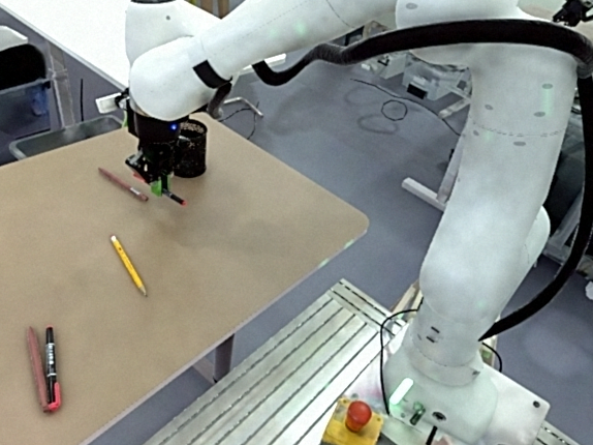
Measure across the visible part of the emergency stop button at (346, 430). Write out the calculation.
Real size: about 7.7 cm
Opposite edges: (328, 422), (374, 444)
Size in pixels = sqrt((374 - 328)^2 + (444 - 422)^2) = 51 px
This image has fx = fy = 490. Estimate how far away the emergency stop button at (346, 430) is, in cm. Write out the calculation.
Depth = focal length * real size / size in pixels = 490 * 7.7 / 51 = 74.0 cm
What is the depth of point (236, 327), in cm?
78.6
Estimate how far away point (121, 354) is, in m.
0.71
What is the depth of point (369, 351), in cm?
95.3
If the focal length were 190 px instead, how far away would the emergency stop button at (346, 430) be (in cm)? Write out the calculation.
Depth = focal length * real size / size in pixels = 190 * 7.7 / 51 = 28.7 cm
